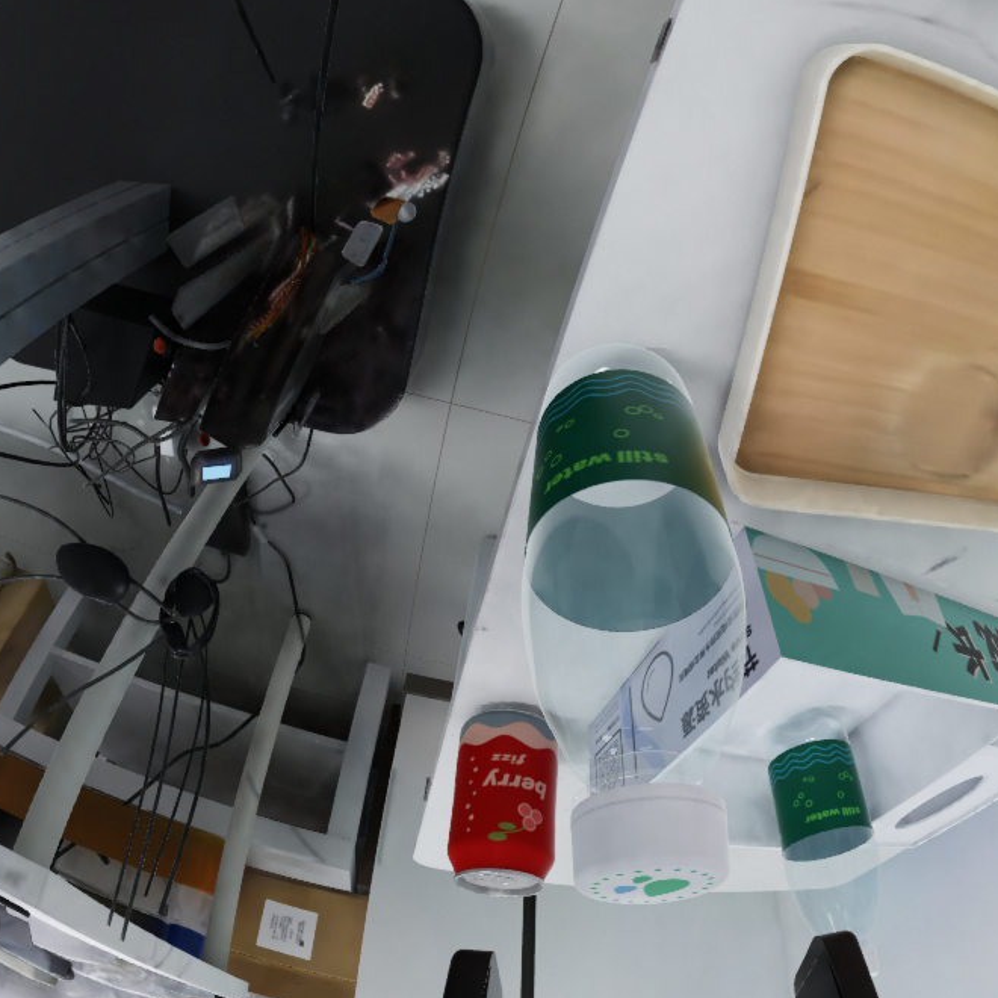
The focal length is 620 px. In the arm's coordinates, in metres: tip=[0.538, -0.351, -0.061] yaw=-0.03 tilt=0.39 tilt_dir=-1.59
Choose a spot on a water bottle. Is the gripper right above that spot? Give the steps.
Water bottle: at (844, 892)
Going straight down, the gripper lands at: (649, 890)
Offset right in the image ≈ 0.138 m
Offset up in the image ≈ -0.223 m
Image right, in the arm's axes = (cos(yaw), sin(yaw)) = (cos(-0.03), sin(-0.03)) = (1.000, -0.030)
Image up, in the arm's axes = (-sin(yaw), cos(yaw)) = (0.030, 1.000)
Move = offset right * image right + offset up * image up = 0.138 * (1.000, -0.030) + (-0.223) * (0.030, 1.000) = (0.131, -0.227) m
New position = tip + move = (0.538, -0.351) + (0.131, -0.227) = (0.669, -0.578) m
Length of the move = sqrt(0.131^2 + (-0.227)^2) = 0.262 m
Lined up (within 0.02 m)? 0.262 >= 0.02, so no
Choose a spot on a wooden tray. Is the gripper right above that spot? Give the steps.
Wooden tray: at (941, 301)
Going straight down, the gripper lands at: (649, 890)
Offset right in the image ≈ 0.131 m
Offset up in the image ≈ 0.059 m
Image right, in the arm's axes = (cos(yaw), sin(yaw)) = (cos(-0.03), sin(-0.03)) = (1.000, -0.030)
Image up, in the arm's axes = (-sin(yaw), cos(yaw)) = (0.030, 1.000)
Move = offset right * image right + offset up * image up = 0.131 * (1.000, -0.030) + 0.059 * (0.030, 1.000) = (0.133, 0.055) m
New position = tip + move = (0.538, -0.351) + (0.133, 0.055) = (0.671, -0.296) m
Length of the move = sqrt(0.133^2 + 0.055^2) = 0.144 m
Lined up (within 0.02 m)? 0.144 >= 0.02, so no
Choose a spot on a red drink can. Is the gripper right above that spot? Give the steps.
Red drink can: at (513, 764)
Going straight down, the gripper lands at: (649, 890)
Offset right in the image ≈ -0.054 m
Offset up in the image ≈ -0.215 m (measured parallel to the ground, though from here the point appears above the landing spot)
Image right, in the arm's axes = (cos(yaw), sin(yaw)) = (cos(-0.03), sin(-0.03)) = (1.000, -0.030)
Image up, in the arm's axes = (-sin(yaw), cos(yaw)) = (0.030, 1.000)
Move = offset right * image right + offset up * image up = -0.054 * (1.000, -0.030) + (-0.215) * (0.030, 1.000) = (-0.060, -0.213) m
New position = tip + move = (0.538, -0.351) + (-0.060, -0.213) = (0.478, -0.564) m
Length of the move = sqrt((-0.060)^2 + (-0.213)^2) = 0.221 m
Lined up (within 0.02 m)? 0.221 >= 0.02, so no
